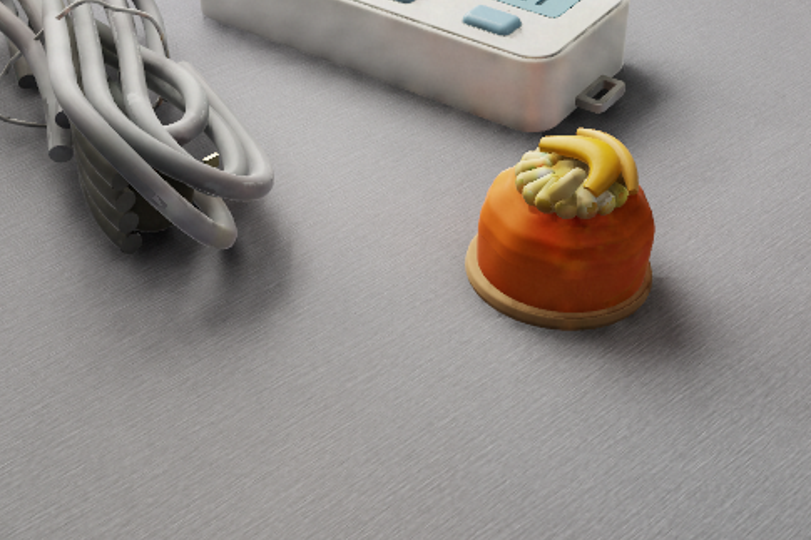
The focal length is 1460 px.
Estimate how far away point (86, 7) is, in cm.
50.8
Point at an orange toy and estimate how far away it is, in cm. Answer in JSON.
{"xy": [594, 231], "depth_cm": 42.6}
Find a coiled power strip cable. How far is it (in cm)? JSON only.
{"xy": [153, 198], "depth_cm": 42.7}
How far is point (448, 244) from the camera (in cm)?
46.7
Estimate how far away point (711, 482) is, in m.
0.386
